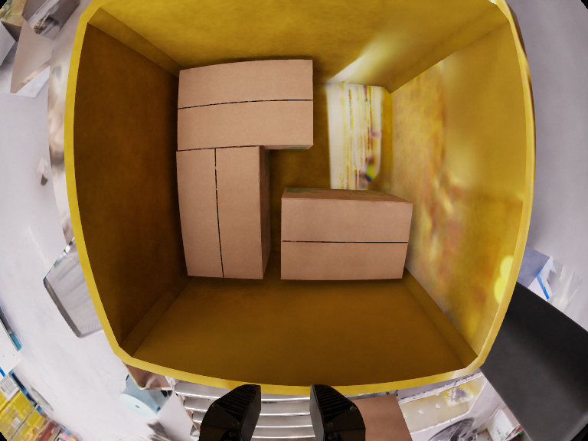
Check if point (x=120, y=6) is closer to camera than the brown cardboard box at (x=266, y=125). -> Yes
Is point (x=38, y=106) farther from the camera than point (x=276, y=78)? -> Yes
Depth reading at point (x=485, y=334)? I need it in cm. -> 16.8 centimeters
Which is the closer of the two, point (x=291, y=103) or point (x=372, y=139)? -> Point (x=291, y=103)
